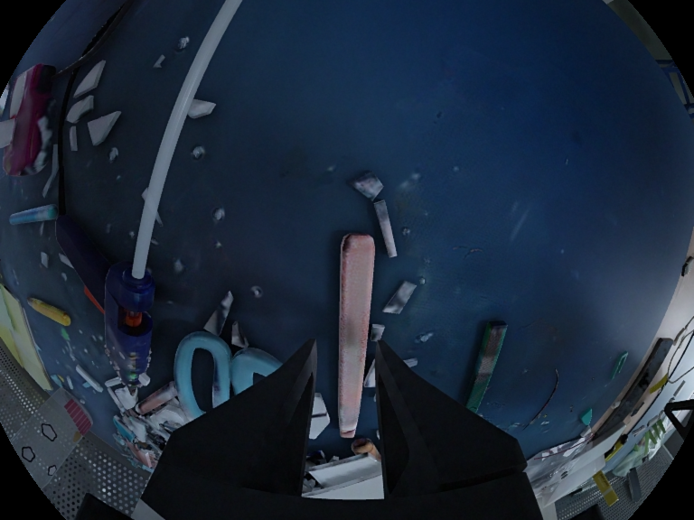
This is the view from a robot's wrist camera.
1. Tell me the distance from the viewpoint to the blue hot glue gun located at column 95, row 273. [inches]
4.1 inches
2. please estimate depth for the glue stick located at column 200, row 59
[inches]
3.0 inches
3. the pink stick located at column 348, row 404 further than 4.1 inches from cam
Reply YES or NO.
YES
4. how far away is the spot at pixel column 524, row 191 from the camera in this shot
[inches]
4.2 inches
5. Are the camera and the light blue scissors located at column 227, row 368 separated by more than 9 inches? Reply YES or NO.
NO
